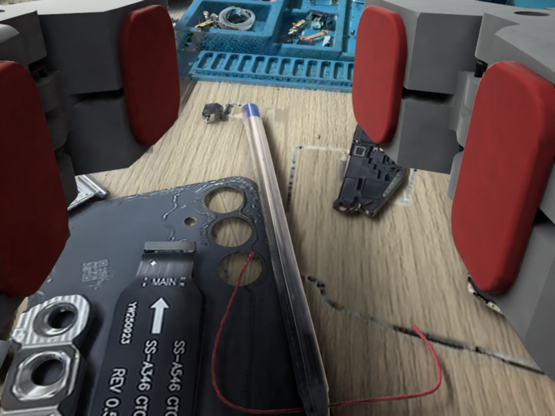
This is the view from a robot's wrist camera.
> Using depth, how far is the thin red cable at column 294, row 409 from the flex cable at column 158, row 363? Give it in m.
about 0.036 m
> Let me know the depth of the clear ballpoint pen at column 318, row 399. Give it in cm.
about 10.6 cm
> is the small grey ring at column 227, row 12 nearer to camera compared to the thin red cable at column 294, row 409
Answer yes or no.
no
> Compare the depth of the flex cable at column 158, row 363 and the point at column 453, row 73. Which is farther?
the flex cable at column 158, row 363
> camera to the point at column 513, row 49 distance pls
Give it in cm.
about 6.5 cm
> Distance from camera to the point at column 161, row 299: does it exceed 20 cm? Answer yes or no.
no
